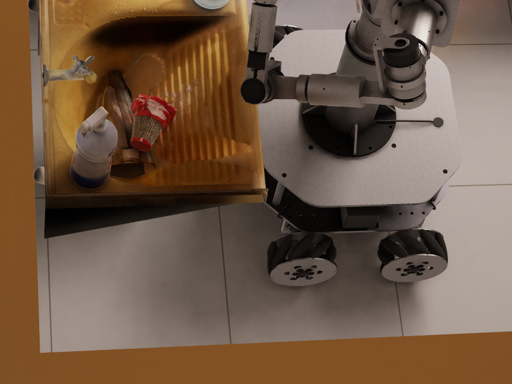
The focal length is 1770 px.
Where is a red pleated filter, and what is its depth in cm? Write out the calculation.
Location: (149, 121)
Endpoints: (130, 139), (162, 98)
Span in pixels = sqrt((162 - 130)**2 + (139 - 98)**2) = 52 px
Real span ~ 11.4 cm
Distance from the camera = focal length * real span / span in pixels = 1770 * 11.4 / 52 = 388.0 cm
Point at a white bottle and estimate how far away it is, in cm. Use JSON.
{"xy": [93, 145], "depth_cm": 363.1}
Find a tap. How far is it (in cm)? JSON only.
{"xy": [49, 75], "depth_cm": 374.9}
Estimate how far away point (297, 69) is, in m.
4.654
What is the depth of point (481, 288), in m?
4.792
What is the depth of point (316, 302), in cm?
469.2
